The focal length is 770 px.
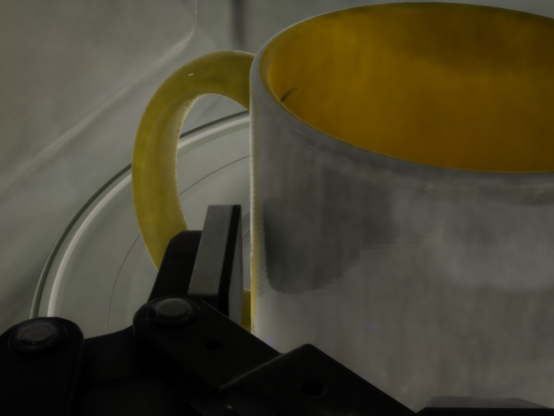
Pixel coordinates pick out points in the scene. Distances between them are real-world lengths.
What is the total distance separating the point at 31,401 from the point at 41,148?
0.163 m

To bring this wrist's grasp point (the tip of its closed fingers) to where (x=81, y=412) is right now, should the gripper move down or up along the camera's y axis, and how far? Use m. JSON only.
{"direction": "down", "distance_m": 0.025}

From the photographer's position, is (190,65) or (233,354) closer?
(233,354)

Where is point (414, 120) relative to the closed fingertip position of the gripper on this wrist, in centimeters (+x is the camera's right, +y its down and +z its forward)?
(0.0, -2.6, 2.7)

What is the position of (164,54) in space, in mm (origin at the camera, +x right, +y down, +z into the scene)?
(-46, -63, 314)

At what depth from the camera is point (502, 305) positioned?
128mm

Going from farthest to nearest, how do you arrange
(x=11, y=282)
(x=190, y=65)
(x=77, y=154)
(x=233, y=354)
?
(x=77, y=154) → (x=11, y=282) → (x=190, y=65) → (x=233, y=354)

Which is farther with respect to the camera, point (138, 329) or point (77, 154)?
point (77, 154)

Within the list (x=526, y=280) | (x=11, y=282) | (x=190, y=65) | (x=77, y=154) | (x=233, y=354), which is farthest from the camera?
(x=77, y=154)

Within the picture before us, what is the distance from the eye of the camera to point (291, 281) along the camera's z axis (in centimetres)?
14.6

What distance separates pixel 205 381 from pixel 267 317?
6.4 cm

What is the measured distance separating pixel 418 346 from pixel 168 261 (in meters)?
0.047

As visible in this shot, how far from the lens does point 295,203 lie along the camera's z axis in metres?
0.136

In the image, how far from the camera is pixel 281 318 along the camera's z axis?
6.07 inches

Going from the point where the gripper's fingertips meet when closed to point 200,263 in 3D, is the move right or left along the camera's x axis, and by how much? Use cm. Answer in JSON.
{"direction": "left", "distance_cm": 4.8}

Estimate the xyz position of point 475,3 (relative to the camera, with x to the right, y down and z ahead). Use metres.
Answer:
(0.088, -0.091, 0.342)

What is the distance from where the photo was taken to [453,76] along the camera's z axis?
0.189m

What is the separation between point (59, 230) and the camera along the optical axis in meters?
0.270

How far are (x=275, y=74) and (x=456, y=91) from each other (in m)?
0.055

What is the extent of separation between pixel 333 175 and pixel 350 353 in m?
0.037

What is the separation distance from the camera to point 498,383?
5.46 inches

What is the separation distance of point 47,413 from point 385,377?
69mm

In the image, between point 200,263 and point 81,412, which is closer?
point 81,412

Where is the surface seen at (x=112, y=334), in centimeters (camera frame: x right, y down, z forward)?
(-2.5, 1.9, 11.6)

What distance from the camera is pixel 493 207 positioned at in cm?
11.7

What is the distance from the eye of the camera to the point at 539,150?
18.6cm

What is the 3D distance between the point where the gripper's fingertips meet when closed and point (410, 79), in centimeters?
4.1
